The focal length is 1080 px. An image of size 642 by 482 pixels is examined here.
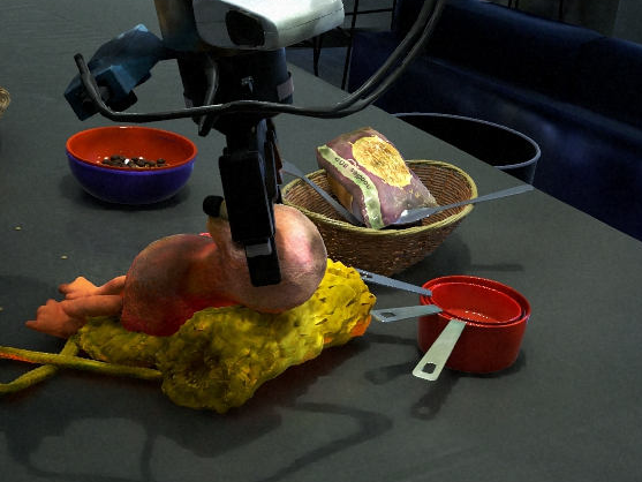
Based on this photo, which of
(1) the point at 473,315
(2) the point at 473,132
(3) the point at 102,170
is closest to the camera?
(1) the point at 473,315

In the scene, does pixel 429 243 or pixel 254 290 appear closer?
pixel 254 290

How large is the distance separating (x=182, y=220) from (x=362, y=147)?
0.655 feet

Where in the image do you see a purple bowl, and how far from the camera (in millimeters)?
(163,183), 1119 millimeters

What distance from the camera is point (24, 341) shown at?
2.826 ft

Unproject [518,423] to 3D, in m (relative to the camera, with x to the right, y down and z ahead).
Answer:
(0.150, 0.139, 0.818)

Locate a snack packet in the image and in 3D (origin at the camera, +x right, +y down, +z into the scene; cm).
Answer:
(348,163), at (2.8, -7.9, 109.3)

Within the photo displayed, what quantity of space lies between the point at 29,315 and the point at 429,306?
0.330 metres

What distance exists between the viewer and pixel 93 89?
0.653 metres

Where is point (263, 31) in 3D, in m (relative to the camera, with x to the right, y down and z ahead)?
(-0.035, -0.128, 0.665)

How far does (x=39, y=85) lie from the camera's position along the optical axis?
1.494 meters

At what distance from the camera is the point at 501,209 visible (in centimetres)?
123.6

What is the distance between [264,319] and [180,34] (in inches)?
8.80

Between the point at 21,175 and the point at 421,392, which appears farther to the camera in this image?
the point at 21,175

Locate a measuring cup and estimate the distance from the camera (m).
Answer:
(491, 310), 0.934 m

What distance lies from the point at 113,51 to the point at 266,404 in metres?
0.280

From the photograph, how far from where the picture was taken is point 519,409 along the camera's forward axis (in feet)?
2.745

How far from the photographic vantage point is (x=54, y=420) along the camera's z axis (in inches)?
30.16

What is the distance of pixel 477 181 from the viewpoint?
1315mm

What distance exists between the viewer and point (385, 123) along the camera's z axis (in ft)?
4.905
